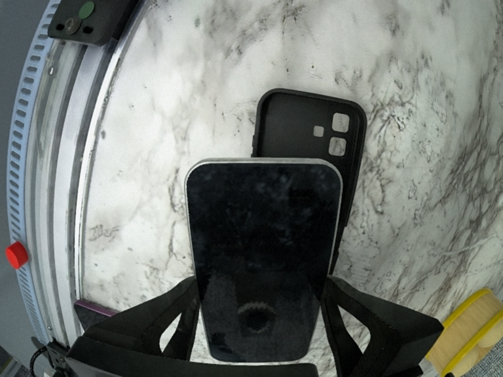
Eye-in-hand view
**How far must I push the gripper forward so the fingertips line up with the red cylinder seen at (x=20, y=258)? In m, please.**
Roughly 0.029 m.

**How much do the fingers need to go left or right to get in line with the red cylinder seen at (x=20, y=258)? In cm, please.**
Maybe 26.9 cm to the left.

